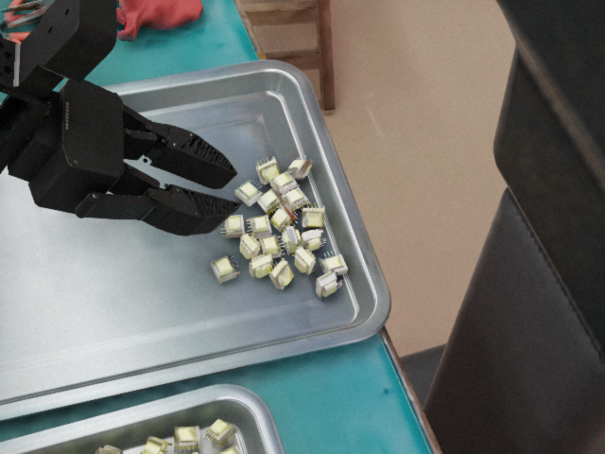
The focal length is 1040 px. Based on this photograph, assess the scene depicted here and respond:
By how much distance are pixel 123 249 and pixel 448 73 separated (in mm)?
1243

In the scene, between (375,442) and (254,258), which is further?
(254,258)

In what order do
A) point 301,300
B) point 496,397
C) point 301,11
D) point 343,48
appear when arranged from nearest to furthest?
point 301,300
point 496,397
point 301,11
point 343,48

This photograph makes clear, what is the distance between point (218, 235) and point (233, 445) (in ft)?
0.589

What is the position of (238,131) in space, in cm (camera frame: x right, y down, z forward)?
(-5.5, -8.3, 90.4)

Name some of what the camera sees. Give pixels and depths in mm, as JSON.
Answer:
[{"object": "tray pile transformer", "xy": [236, 225], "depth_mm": 830}, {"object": "wooden stool", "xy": [317, 53], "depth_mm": 1764}]

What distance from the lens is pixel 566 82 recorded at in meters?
0.559

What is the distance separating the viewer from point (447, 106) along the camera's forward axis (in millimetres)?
1910

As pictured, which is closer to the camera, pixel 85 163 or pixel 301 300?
pixel 85 163

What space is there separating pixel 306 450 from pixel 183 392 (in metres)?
0.097

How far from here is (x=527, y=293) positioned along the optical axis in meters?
0.763

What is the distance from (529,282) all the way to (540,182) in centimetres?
10.2

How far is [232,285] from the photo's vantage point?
0.815 metres

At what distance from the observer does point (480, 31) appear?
2026 mm

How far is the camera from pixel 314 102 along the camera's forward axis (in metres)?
0.904

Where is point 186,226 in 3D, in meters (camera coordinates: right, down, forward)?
(-0.085, 0.000, 0.765)

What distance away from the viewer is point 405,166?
182.2 centimetres

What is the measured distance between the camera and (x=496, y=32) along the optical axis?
202.8 centimetres
